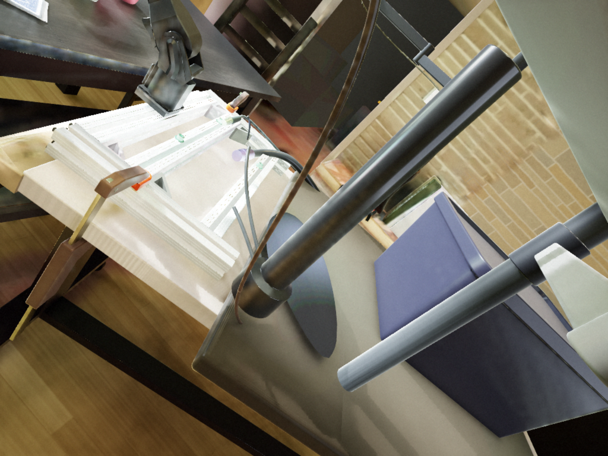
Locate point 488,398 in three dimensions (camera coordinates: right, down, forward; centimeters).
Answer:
(35.2, 32.5, 65.6)

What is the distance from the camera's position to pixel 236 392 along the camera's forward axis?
0.38 metres

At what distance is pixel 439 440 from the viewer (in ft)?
1.83

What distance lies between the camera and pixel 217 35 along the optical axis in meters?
1.38

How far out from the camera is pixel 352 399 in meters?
0.48

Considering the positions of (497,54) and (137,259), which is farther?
(137,259)

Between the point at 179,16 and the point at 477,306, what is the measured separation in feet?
1.91

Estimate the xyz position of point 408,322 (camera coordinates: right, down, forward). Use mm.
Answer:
(184, 165, 606)

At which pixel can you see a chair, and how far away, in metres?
(270,36), 1.855 metres

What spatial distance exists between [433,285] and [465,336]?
0.10 metres

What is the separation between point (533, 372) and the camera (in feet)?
1.97

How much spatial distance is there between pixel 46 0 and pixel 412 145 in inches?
30.47

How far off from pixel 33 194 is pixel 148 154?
0.507ft

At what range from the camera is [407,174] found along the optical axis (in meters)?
0.32

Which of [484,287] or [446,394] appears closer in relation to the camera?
[484,287]

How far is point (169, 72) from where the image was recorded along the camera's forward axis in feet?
1.81

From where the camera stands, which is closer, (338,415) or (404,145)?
(404,145)

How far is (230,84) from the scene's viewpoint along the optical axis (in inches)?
42.85
